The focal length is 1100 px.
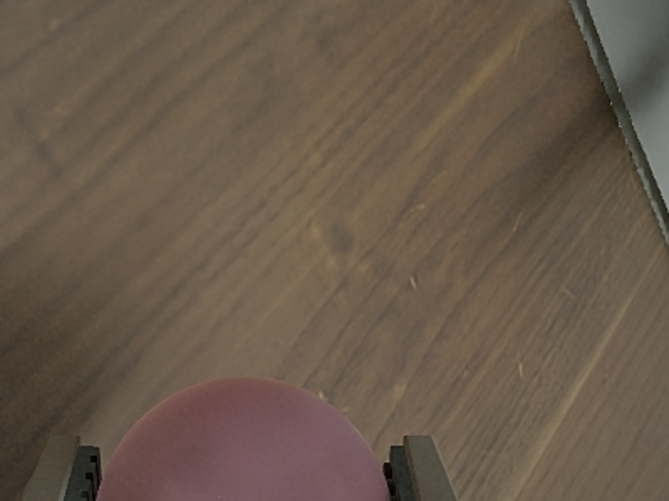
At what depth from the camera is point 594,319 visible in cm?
38.5

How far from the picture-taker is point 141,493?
13.5 cm

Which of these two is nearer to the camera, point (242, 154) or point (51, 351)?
point (51, 351)

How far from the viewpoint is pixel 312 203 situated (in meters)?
0.282

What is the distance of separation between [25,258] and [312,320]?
8.5 centimetres

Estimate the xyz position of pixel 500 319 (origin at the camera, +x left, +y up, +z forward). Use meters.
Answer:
(-0.051, -0.021, 0.341)

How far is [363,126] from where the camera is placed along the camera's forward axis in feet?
0.986

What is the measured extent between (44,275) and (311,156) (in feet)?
0.290

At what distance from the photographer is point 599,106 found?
40.3 centimetres

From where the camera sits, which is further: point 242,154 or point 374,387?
point 374,387

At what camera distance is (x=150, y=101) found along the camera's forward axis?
9.63 inches

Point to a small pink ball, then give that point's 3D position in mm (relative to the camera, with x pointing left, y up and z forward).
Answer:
[255,490], at (10, -29, 132)

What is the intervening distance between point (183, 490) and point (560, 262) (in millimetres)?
258

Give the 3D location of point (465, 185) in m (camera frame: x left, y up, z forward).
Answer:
(-0.039, 0.020, 0.334)

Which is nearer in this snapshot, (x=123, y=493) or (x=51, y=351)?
(x=123, y=493)

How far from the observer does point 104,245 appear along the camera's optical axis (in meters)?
0.231

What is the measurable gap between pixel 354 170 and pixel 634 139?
0.536 ft

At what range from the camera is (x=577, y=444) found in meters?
0.368
